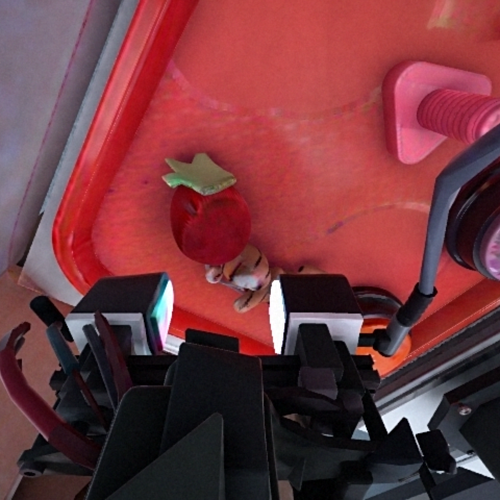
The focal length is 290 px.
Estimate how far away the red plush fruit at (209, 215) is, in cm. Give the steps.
True span ≈ 6.0 cm
Endpoints: (198, 153), (218, 264)
Span in the image = √((218 − 198)² + (264 − 153)²) = 113 px
Depth = focal length × true span / span in the image = 290 × 6.0 / 113 = 15.4 cm
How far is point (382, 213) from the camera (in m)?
0.192
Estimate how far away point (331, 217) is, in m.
0.193
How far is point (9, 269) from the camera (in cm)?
22.5
